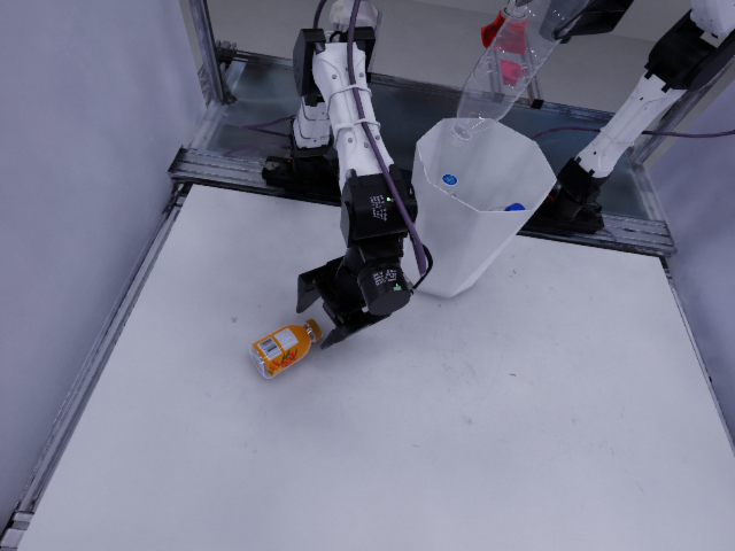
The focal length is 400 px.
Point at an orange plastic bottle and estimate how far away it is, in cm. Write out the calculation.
Pixel: (296, 343)
Edges: (255, 364), (314, 329)
Size in the image = √((314 − 255)² + (364 − 329)²) = 69 px
Real size ≈ 11.8 cm
Depth = focal length × real size ÷ size in the image = 400 × 11.8 ÷ 69 = 68.4 cm
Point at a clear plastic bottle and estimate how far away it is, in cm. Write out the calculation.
Pixel: (517, 41)
Edges: (489, 46), (533, 76)
Size in the image = √((533 − 489)² + (76 − 46)²) = 53 px
Real size ≈ 6.1 cm
Depth = focal length × real size ÷ size in the image = 400 × 6.1 ÷ 53 = 46.0 cm
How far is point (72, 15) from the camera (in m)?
0.583
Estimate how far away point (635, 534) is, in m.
0.629
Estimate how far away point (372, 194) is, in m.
0.458
